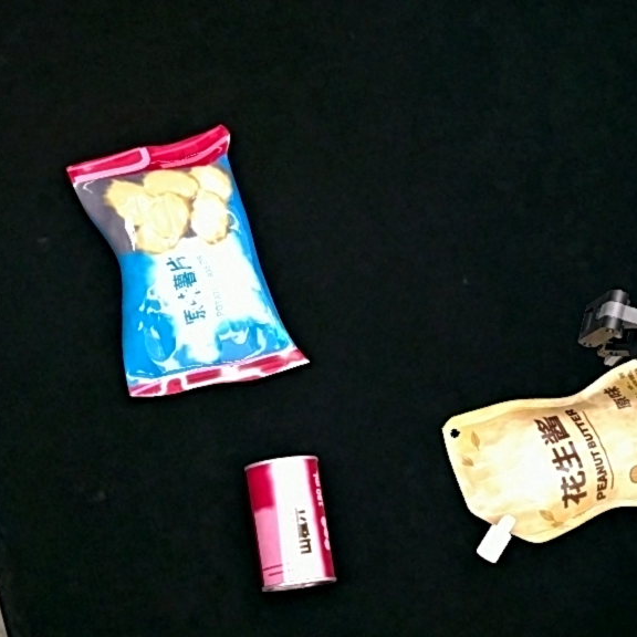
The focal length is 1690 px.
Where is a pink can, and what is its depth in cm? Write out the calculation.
Pixel: (294, 517)
Opposite edges: (280, 457), (299, 588)
Apparent span = sqrt((299 - 280)^2 + (588 - 457)^2) = 132 px
Real span ≈ 9.8 cm
Depth = focal length * real span / apparent span = 1690 * 9.8 / 132 = 125.5 cm
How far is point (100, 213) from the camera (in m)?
1.27
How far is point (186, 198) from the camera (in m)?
1.26
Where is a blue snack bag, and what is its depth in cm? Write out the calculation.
Pixel: (176, 244)
Opposite edges: (154, 146), (220, 382)
Apparent span = sqrt((220 - 154)^2 + (382 - 146)^2) = 245 px
Real span ≈ 19.0 cm
Depth = focal length * real span / apparent span = 1690 * 19.0 / 245 = 131.1 cm
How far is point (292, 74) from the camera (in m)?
1.31
